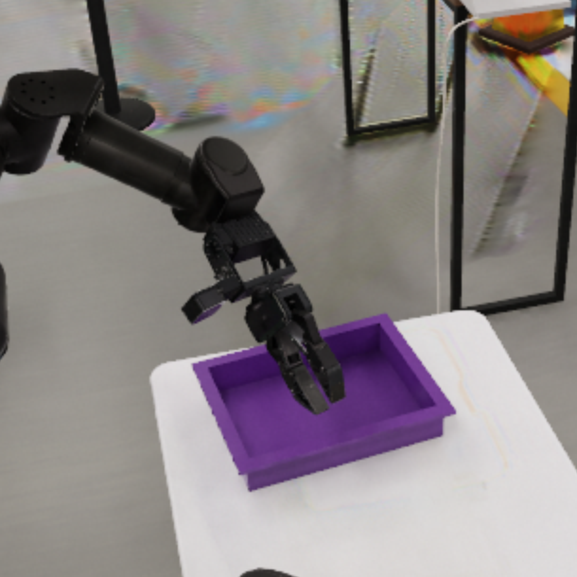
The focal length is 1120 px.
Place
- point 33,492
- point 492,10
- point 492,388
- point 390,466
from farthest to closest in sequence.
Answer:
point 33,492 > point 492,10 > point 492,388 > point 390,466

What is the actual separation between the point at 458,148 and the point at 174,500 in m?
1.539

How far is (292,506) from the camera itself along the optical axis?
163.8cm

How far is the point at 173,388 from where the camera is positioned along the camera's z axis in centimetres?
188.2

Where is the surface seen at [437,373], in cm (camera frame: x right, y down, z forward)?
(24.9, 14.2, 186.5)

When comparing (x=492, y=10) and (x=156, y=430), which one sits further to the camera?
(x=156, y=430)

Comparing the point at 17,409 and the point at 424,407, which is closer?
the point at 424,407

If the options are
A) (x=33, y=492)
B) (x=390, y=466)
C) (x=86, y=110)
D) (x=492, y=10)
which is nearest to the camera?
(x=86, y=110)

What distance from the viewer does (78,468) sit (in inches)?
111.69

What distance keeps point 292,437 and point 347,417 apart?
97 millimetres

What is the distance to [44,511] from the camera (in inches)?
107.04

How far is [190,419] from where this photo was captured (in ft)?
5.955

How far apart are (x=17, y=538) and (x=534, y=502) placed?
57.94 inches

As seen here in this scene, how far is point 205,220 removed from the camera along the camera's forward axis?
5.101 feet

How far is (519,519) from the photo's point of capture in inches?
62.39

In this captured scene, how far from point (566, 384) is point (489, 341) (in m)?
1.120

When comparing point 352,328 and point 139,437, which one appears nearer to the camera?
point 352,328

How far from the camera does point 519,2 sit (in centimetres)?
258.5

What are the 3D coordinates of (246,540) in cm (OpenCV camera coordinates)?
(-5.9, 35.9, 158.9)

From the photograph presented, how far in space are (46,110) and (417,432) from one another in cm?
72.9

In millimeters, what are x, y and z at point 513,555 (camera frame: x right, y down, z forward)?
(310, 367, 1531)

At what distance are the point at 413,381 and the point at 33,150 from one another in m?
0.701

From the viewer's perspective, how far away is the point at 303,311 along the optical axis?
1.482 metres
